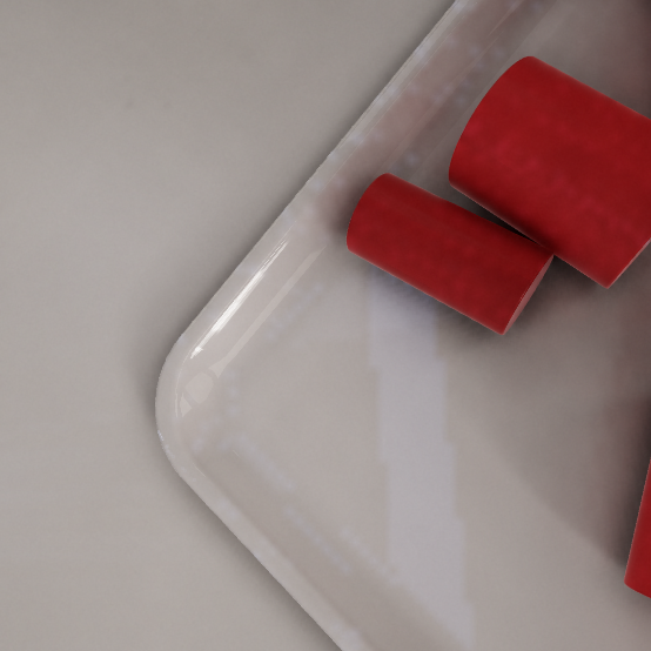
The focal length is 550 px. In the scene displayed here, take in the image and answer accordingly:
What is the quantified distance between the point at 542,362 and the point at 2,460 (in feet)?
0.60

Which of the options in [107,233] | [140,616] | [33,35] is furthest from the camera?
[33,35]

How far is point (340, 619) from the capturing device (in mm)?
140

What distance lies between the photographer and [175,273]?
0.19 metres

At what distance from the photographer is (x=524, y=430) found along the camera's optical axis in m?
0.15

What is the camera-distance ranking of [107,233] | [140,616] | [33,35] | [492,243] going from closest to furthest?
[492,243] < [140,616] < [107,233] < [33,35]

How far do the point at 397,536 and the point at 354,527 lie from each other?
0.01m

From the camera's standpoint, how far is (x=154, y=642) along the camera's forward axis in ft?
0.53

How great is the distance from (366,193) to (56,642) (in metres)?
0.17

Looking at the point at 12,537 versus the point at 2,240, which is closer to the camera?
the point at 12,537

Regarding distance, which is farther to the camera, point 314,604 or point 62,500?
point 62,500

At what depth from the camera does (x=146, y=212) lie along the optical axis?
0.20 meters

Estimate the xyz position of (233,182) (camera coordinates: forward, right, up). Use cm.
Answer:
(19.3, -3.2, 4.8)

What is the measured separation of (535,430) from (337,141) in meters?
0.11

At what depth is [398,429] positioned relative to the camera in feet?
0.51

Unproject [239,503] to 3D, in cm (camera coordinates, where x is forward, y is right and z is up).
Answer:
(15.5, -2.5, -5.2)

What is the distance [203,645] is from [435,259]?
13.2 centimetres

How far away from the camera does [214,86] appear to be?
204 mm

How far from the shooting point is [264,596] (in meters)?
0.16

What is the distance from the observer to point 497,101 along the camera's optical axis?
13.4 centimetres

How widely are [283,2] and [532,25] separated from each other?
0.279 ft

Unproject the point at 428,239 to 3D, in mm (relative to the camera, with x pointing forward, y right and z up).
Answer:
(142, 26, 21)

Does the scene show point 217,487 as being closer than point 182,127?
Yes
